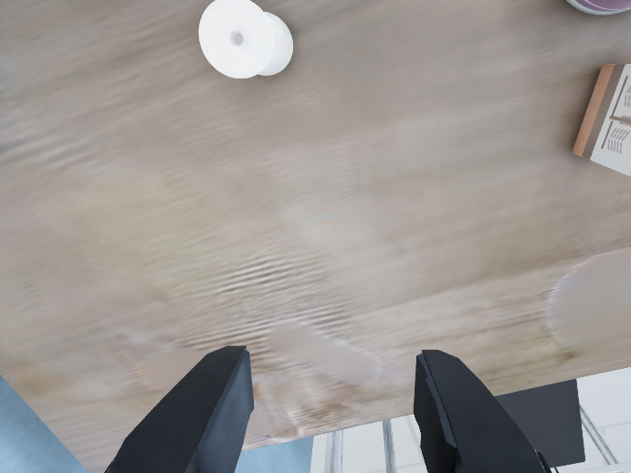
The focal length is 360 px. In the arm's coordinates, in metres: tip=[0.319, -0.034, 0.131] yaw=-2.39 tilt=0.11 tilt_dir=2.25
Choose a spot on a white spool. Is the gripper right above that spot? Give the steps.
White spool: at (245, 47)
Going straight down, the gripper lands at: (343, 223)
Offset right in the picture ≈ -0.037 m
Offset up in the picture ≈ 0.098 m
Picture right, in the arm's axes = (cos(yaw), sin(yaw)) = (cos(-2.39), sin(-2.39)) = (-0.731, -0.683)
Picture up, in the arm's axes = (-sin(yaw), cos(yaw)) = (0.683, -0.731)
Move = offset right × picture right + offset up × picture up = -0.037 × (-0.731, -0.683) + 0.098 × (0.683, -0.731) = (0.094, -0.046) m
New position = tip + move = (0.319, -0.034) + (0.094, -0.046) = (0.413, -0.080) m
Length of the move = √(0.094² + (-0.046)²) = 0.105 m
Lined up (within 0.02 m)? 0.105 ≥ 0.02, so no
